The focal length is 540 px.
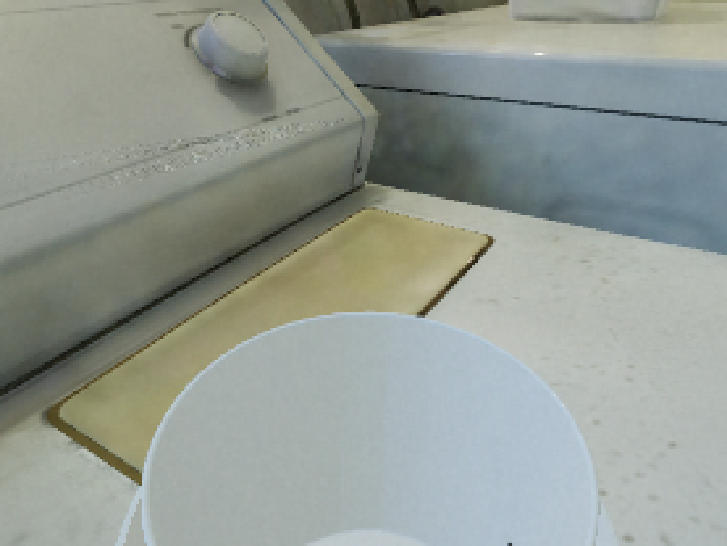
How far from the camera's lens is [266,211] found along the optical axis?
1.031 feet

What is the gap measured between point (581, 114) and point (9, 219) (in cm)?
36.6

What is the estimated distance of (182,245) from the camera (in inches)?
10.51

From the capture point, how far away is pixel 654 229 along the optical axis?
40.4 cm

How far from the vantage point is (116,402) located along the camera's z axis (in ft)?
0.673

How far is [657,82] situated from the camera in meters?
0.364

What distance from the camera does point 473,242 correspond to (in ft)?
1.020

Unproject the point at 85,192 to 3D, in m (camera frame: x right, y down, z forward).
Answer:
(-0.114, -0.033, 0.223)

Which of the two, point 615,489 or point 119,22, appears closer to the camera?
point 615,489

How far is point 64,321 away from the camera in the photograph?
228 millimetres

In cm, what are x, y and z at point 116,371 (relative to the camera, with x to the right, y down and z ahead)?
(-10.1, 4.1, 22.1)

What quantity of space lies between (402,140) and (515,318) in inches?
11.32

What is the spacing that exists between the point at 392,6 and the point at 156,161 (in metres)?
0.985

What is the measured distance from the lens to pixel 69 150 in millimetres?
229

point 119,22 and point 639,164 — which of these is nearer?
point 119,22

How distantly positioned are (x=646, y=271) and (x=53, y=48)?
31.0 centimetres

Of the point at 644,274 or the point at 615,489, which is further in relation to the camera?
the point at 644,274

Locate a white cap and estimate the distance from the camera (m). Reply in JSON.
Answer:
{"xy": [263, 455], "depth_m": 0.102}
